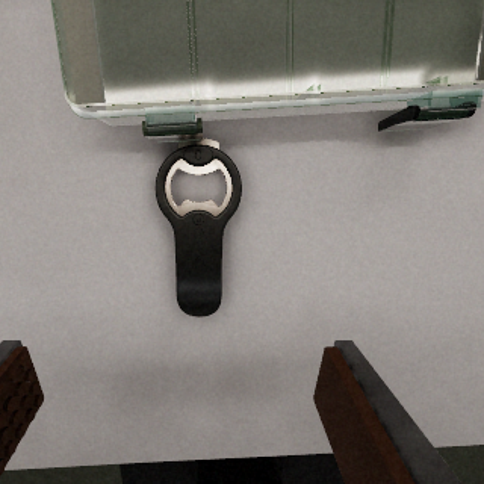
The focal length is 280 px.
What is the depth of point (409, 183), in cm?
15.4
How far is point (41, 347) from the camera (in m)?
0.17
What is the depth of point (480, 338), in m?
0.17
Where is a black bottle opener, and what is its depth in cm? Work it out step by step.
Pixel: (194, 220)
Opposite edges: (198, 141), (198, 317)
Span in the image = 317 - 141 = 176 px
True span ≈ 9.7 cm
Depth = focal length × true span / span in the image = 280 × 9.7 / 176 = 15.4 cm
